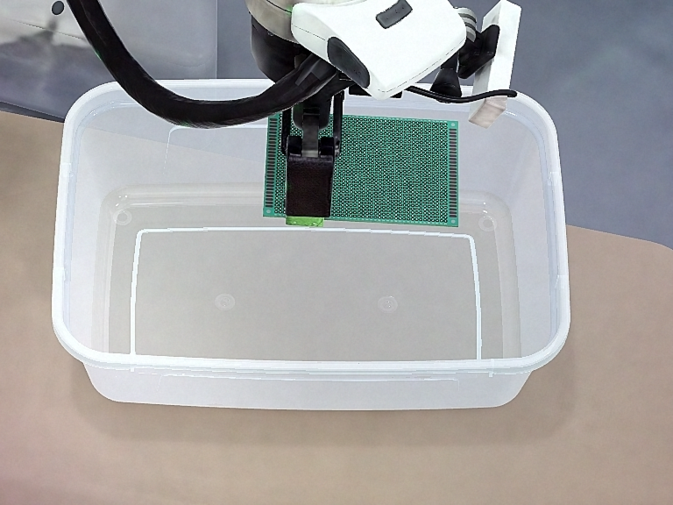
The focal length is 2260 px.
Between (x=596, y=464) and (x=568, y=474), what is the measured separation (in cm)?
2.1

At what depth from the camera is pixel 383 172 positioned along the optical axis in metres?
1.406

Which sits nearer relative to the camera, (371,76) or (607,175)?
(371,76)

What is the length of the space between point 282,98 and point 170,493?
34.8cm

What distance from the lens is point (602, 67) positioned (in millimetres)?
2786

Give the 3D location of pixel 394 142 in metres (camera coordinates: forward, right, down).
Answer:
(1.419, 0.037, -0.069)

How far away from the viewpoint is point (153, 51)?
2.527 metres

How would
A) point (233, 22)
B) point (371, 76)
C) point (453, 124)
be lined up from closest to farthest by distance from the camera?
1. point (371, 76)
2. point (453, 124)
3. point (233, 22)

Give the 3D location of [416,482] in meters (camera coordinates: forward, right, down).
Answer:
(1.488, 0.053, 0.152)

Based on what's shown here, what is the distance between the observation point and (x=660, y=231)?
8.740 ft

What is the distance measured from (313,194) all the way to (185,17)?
1.273 metres

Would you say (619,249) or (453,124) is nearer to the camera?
(453,124)

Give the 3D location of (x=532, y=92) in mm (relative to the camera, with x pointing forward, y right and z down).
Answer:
(2761, 239, -195)

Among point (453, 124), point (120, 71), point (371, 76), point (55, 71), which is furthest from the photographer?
point (55, 71)

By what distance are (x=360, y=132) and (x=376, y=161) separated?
0.079 ft

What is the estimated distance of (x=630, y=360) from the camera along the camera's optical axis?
1.545 meters

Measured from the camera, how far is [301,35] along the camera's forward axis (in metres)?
1.225

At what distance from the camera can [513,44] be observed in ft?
4.232

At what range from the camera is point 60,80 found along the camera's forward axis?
2.614 meters

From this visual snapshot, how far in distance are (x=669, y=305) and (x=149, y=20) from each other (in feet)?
3.643

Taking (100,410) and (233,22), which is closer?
(100,410)

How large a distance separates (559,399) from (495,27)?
0.341 meters

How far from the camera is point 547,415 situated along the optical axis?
1.520 meters
